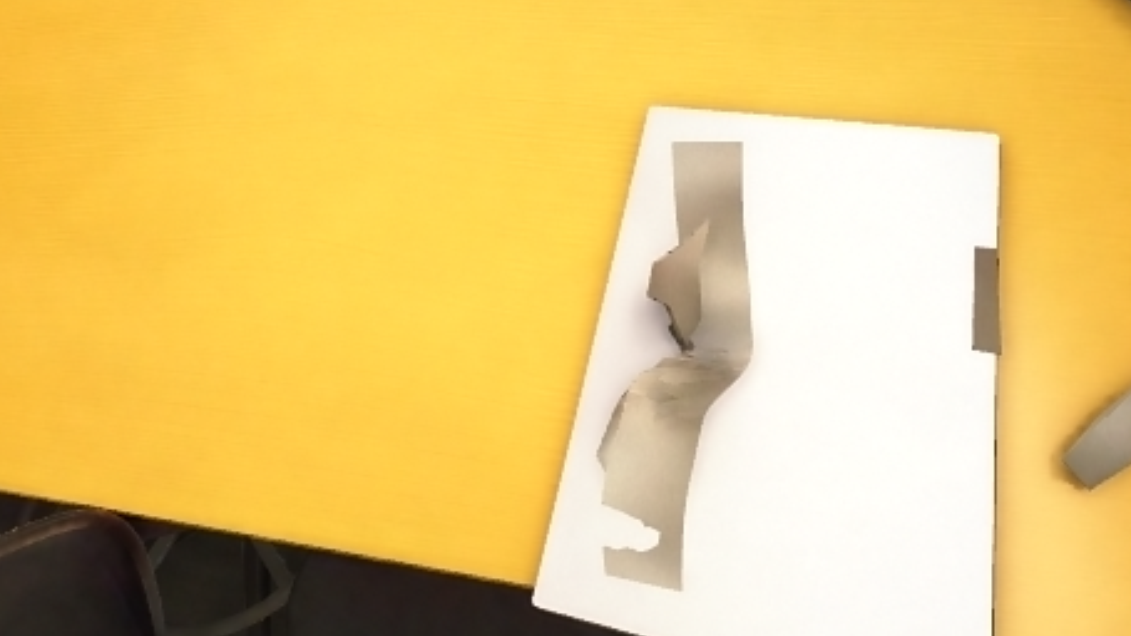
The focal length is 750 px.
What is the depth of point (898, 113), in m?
0.456
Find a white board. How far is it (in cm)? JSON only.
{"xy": [791, 247], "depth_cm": 42.0}
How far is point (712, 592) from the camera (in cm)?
34.5
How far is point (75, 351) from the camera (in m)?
0.492
